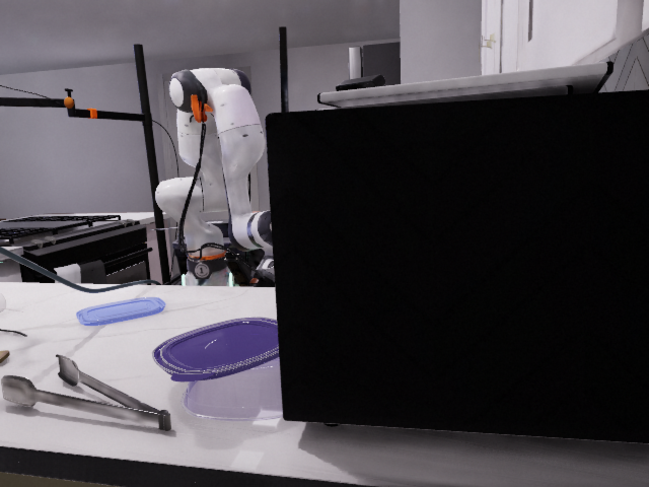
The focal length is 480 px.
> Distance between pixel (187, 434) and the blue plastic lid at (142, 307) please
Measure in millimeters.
approx 490 mm
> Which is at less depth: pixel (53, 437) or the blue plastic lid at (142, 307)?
Pixel (53, 437) is the nearer one.
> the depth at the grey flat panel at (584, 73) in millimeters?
It's roughly 365 mm from the lens.
